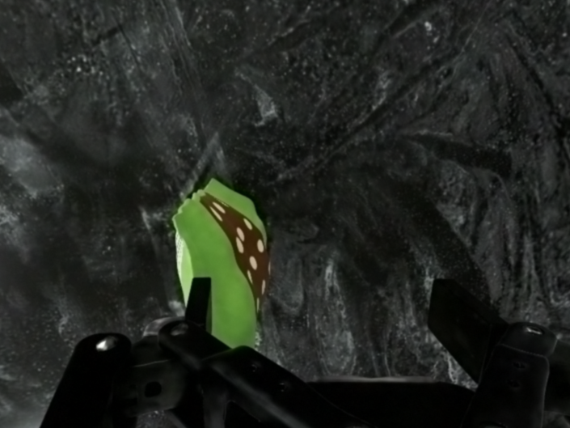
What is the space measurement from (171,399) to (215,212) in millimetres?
177

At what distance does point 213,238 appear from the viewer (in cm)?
24.4

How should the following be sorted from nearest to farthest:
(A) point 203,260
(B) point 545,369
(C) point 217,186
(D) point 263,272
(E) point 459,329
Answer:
(B) point 545,369, (E) point 459,329, (A) point 203,260, (D) point 263,272, (C) point 217,186

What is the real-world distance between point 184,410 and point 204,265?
0.115 m

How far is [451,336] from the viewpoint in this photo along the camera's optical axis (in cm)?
15.4

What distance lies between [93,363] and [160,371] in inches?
0.78

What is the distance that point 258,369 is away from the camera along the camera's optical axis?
0.092 m

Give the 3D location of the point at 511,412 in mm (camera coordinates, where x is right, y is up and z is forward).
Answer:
(43, -39, 83)

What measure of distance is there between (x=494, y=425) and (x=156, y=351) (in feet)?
0.269

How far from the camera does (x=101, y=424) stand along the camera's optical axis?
0.080 m

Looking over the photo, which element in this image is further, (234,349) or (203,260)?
(203,260)

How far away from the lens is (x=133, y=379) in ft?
0.348

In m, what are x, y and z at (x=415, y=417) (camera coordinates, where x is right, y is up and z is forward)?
(0.027, -0.044, 0.090)

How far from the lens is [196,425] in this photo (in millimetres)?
107

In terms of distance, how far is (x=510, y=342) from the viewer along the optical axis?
116mm

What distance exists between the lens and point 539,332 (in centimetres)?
12.5

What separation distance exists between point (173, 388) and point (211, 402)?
0.068 ft

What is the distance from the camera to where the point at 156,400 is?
0.110 metres

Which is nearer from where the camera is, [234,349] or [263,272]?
[234,349]

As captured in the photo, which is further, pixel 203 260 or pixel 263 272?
pixel 263 272

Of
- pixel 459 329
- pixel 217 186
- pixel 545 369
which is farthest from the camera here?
pixel 217 186

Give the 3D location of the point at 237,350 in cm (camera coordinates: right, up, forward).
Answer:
(-1.2, -3.3, 9.8)
